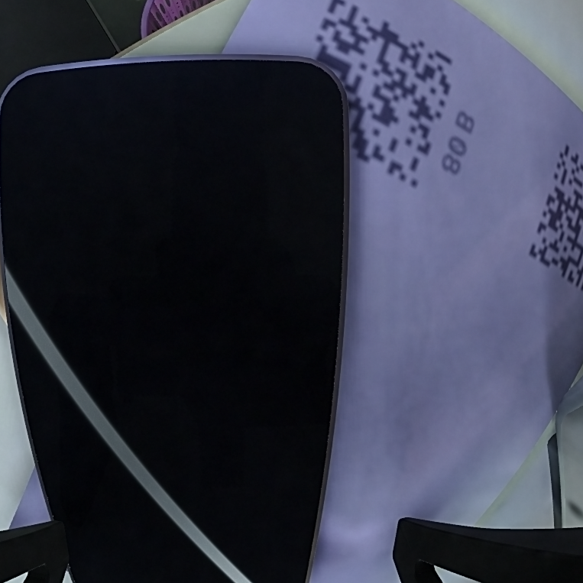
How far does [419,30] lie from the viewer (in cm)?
9.0

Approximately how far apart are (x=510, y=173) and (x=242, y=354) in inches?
3.40

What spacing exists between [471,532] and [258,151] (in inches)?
3.64

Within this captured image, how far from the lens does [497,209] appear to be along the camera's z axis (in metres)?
0.10

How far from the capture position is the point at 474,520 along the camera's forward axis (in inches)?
5.30

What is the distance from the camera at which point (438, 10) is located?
0.295 ft

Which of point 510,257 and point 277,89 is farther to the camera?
point 510,257

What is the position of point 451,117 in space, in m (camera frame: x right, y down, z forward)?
(0.043, -0.043, 0.097)

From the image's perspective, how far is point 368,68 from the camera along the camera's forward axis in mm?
91

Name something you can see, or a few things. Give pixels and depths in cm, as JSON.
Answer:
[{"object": "black phone", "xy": [160, 497], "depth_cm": 9.6}, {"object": "purple waste basket", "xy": [147, 14], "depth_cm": 51.5}]

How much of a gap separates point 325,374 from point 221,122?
59 millimetres

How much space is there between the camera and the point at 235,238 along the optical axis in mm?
84

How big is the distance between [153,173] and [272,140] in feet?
0.08

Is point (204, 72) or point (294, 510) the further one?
point (294, 510)

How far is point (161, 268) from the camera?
0.08 metres

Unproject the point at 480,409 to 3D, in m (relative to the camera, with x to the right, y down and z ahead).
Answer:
(0.060, 0.037, 0.120)

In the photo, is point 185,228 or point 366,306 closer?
point 185,228

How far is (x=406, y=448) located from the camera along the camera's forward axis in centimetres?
11.8
